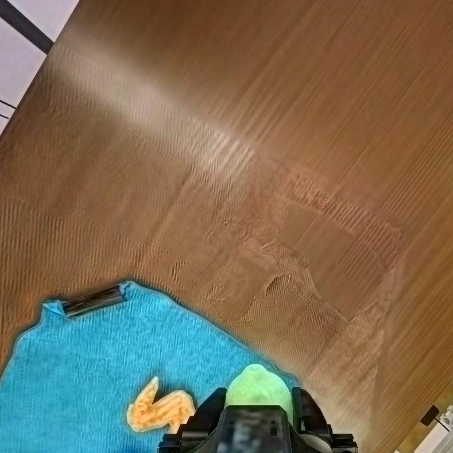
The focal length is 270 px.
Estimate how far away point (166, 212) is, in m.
0.23
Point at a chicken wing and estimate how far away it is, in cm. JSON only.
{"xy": [171, 406], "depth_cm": 22.2}
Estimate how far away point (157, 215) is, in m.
0.23
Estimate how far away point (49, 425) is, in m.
0.24
